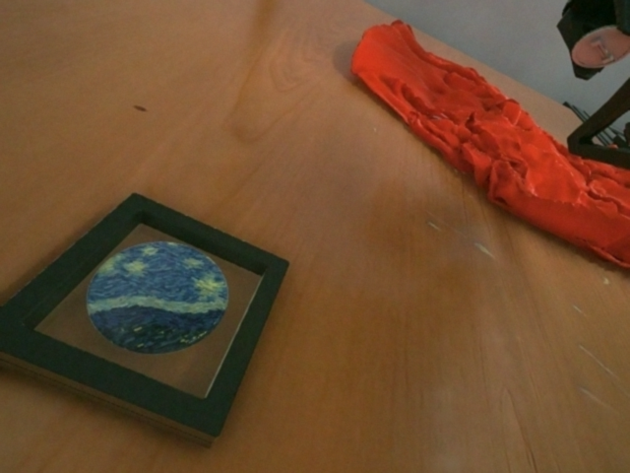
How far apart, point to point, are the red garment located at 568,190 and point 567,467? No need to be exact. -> 25 centimetres
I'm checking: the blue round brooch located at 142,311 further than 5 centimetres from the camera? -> yes
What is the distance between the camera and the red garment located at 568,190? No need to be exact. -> 31 centimetres
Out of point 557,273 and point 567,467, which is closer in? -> point 567,467
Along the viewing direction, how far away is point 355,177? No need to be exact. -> 23 centimetres
